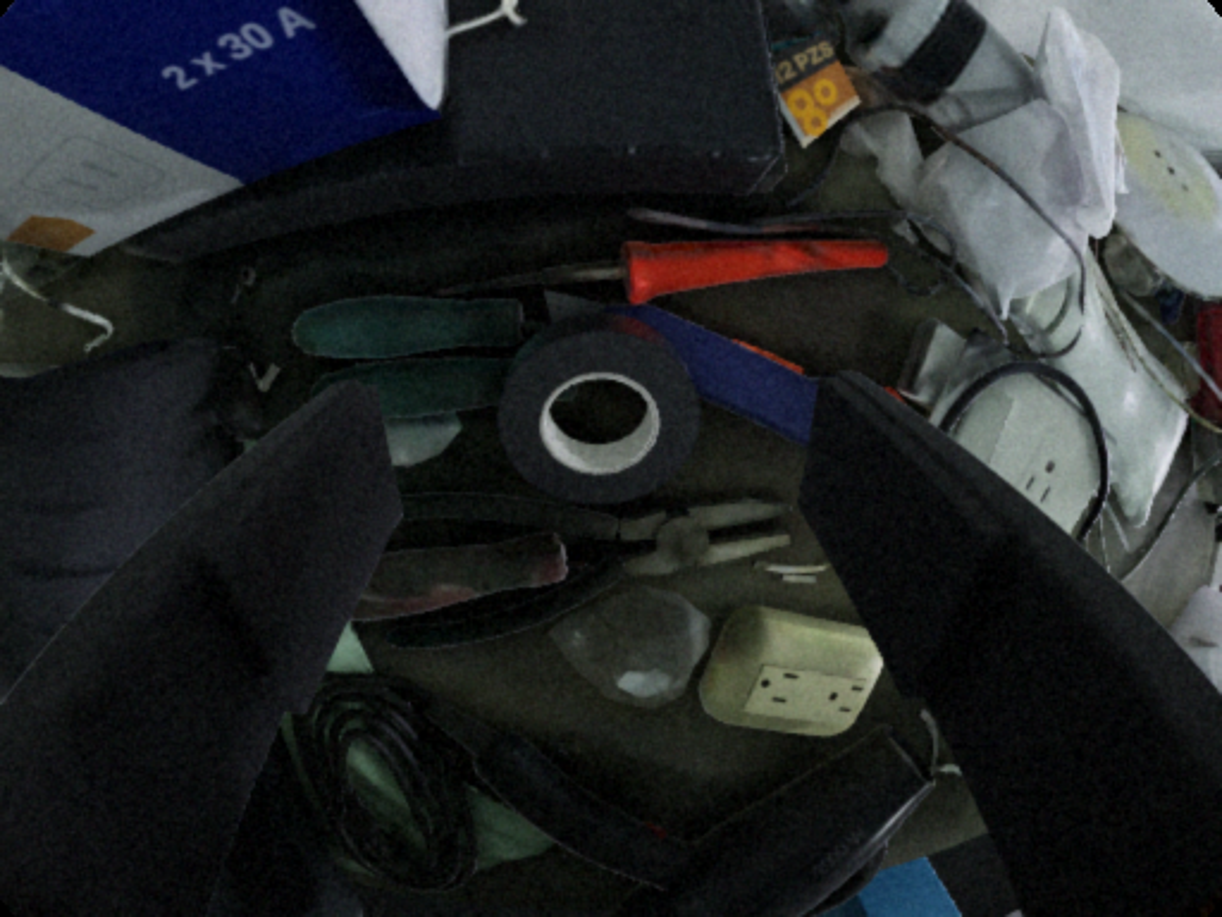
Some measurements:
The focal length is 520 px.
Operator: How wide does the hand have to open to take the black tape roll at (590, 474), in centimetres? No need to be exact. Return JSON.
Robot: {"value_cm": 8}
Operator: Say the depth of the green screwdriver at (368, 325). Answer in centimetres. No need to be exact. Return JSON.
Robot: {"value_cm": 20}
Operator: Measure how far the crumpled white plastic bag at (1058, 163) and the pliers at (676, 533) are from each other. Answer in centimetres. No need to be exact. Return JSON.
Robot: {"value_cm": 26}
